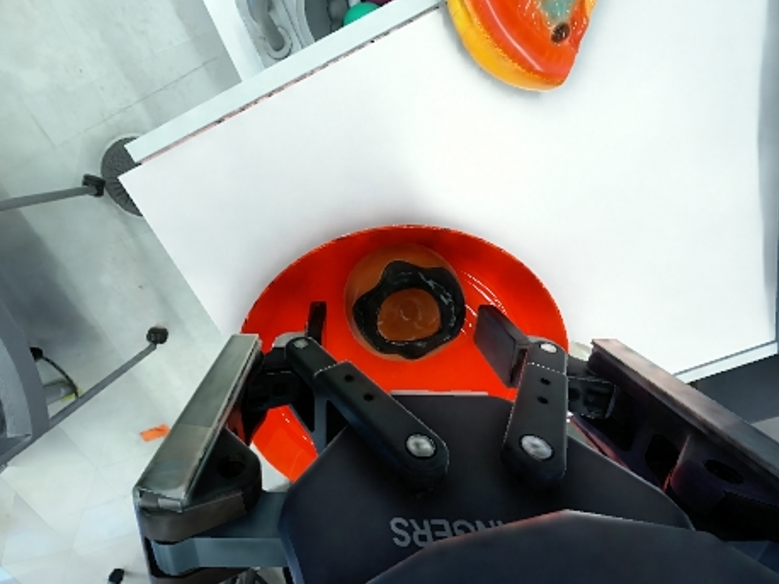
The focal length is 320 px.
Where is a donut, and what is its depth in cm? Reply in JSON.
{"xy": [398, 305], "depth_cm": 15.7}
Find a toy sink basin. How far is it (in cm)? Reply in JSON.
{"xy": [315, 16], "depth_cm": 46.7}
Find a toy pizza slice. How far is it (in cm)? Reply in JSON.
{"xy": [499, 9], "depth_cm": 12.1}
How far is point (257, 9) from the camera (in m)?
0.330
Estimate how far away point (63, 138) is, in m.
0.895
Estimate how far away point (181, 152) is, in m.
0.153
